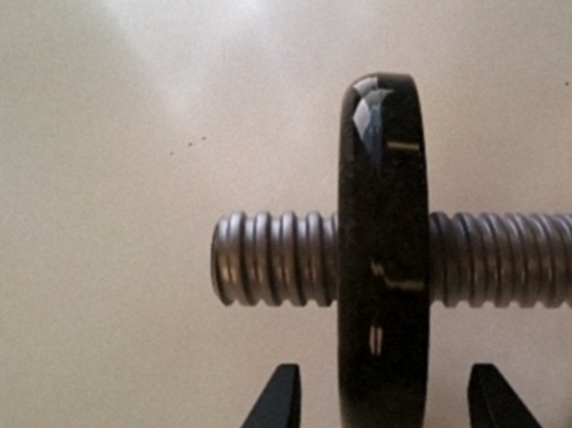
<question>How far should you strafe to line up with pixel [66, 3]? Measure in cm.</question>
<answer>18.5 centimeters left.</answer>
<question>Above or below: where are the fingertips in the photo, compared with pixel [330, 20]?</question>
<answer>Below.</answer>
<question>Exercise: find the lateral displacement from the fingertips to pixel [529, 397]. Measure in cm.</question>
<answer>5.1 centimeters right.</answer>
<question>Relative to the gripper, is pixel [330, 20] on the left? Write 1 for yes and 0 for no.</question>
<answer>1</answer>
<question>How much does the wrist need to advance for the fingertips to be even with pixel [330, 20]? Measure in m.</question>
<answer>About 0.228 meters.</answer>
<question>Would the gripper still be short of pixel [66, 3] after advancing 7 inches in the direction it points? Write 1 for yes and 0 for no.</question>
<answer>1</answer>
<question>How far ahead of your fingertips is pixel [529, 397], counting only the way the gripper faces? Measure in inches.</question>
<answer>About 1.5 inches.</answer>
